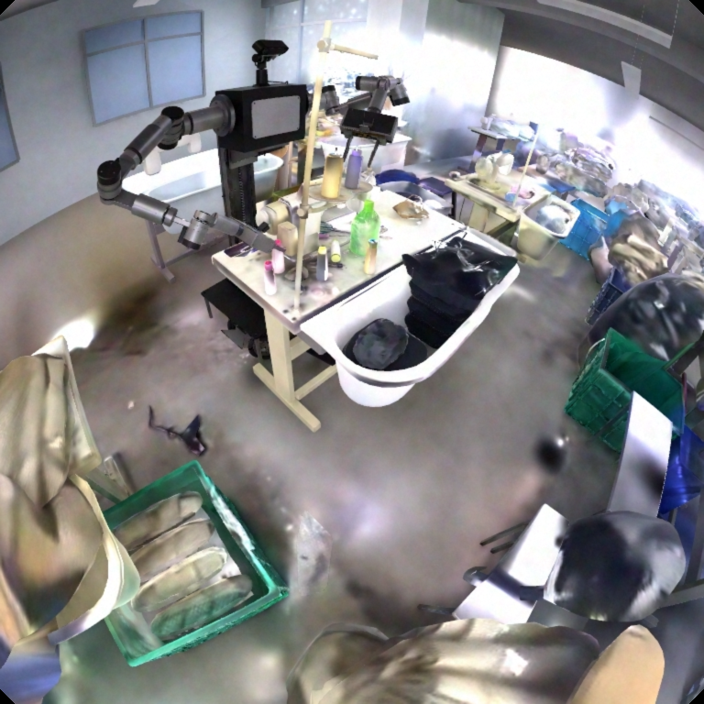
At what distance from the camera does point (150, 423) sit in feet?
4.83

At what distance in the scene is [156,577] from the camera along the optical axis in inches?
30.30

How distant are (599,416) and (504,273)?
44.63 inches

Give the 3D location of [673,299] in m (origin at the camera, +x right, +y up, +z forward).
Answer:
(1.912, 0.314, 1.329)

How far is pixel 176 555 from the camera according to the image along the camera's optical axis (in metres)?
0.82

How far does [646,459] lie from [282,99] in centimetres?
203.9

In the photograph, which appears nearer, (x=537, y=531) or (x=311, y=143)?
(x=311, y=143)

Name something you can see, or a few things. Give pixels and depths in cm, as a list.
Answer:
- white bench (640,456): 101.7 cm
- purple-grey cylinder (354,160): 84.3 cm
- dark cloth (381,341): 99.2 cm

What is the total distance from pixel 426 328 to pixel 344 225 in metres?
0.55

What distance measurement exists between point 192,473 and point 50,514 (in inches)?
21.85

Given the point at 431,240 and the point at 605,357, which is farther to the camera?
the point at 605,357

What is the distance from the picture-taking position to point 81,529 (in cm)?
47.8

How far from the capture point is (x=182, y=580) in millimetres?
776

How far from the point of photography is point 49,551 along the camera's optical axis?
40.2 centimetres

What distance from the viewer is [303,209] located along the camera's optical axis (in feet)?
2.47

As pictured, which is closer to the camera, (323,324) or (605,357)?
(323,324)

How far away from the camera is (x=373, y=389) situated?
3.182 ft

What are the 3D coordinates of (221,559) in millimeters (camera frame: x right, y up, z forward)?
(-408, -648, 855)
